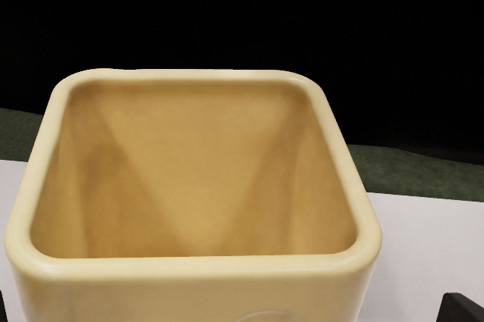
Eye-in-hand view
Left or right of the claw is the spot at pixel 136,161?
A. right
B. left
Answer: B.
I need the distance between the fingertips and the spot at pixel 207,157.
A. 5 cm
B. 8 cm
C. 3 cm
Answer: B.
